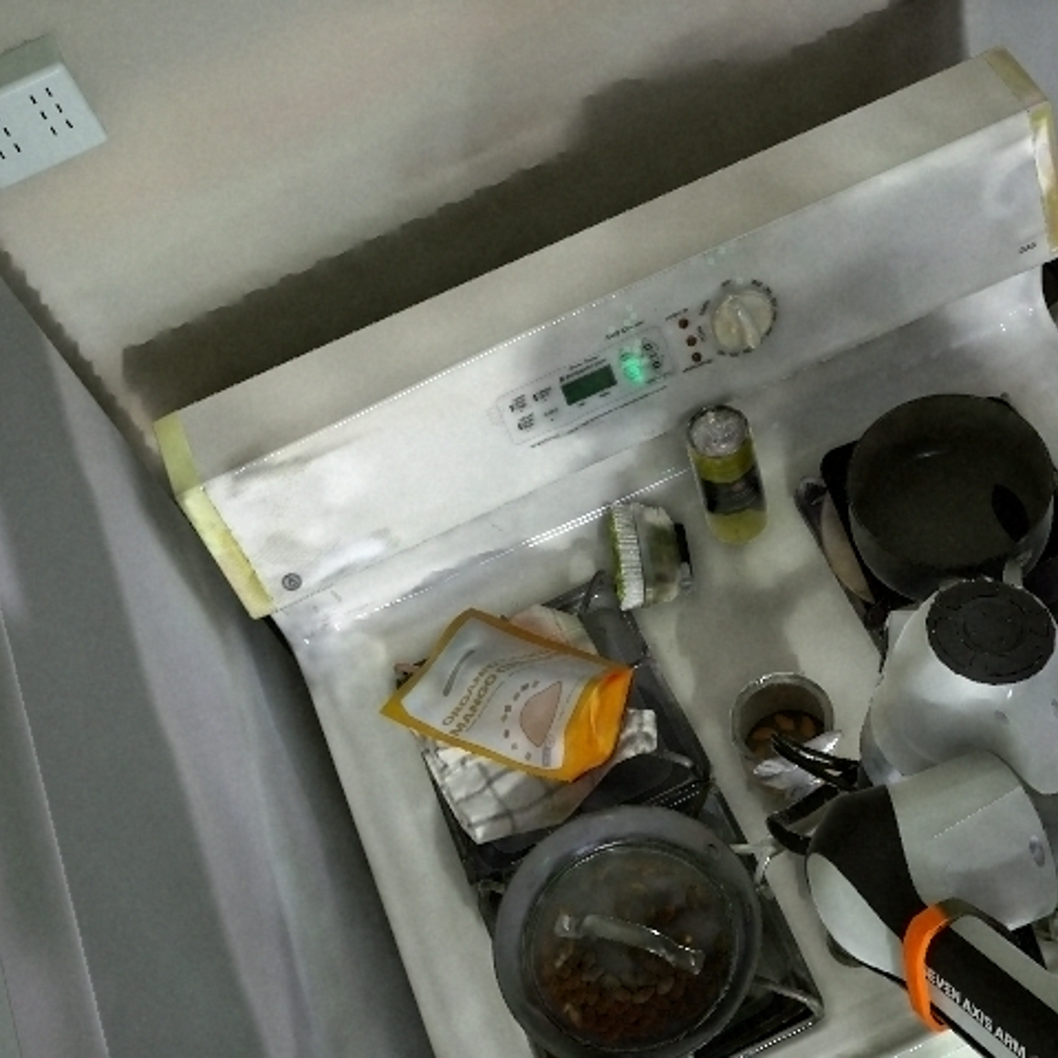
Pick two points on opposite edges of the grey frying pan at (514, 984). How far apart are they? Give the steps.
Real size ≈ 20.4 cm
Opposite edges: (498, 904), (755, 967)
Size in the image = √((755 - 498)² + (967 - 904)²) = 265 px
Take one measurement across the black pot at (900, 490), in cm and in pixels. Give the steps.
Real size ≈ 16.7 cm
Opposite edges: (849, 498), (1053, 498)
Size in the image = 1053 - 849 = 204 px
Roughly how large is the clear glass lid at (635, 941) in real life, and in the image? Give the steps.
Real size ≈ 16.5 cm
Opposite edges: (553, 1024), (707, 870)
Size in the image = √((707 - 553)² + (1024 - 870)²) = 218 px
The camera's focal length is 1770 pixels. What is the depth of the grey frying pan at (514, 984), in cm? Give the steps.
Distance = focal length · real size / size in the image = 1770 · 20.4 / 265 = 136.3 cm
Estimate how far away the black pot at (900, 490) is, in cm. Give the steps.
Distance = focal length · real size / size in the image = 1770 · 16.7 / 204 = 144.9 cm
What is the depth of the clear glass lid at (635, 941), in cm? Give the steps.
Distance = focal length · real size / size in the image = 1770 · 16.5 / 218 = 134.0 cm
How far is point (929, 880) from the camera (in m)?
0.895
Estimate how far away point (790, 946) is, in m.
1.385
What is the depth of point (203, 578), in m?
1.498
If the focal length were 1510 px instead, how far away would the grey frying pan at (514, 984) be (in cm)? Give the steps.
Distance = focal length · real size / size in the image = 1510 · 20.4 / 265 = 116.2 cm
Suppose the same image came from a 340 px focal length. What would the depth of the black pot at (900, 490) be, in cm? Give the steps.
Distance = focal length · real size / size in the image = 340 · 16.7 / 204 = 27.8 cm
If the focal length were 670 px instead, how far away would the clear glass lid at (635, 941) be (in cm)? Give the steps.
Distance = focal length · real size / size in the image = 670 · 16.5 / 218 = 50.7 cm
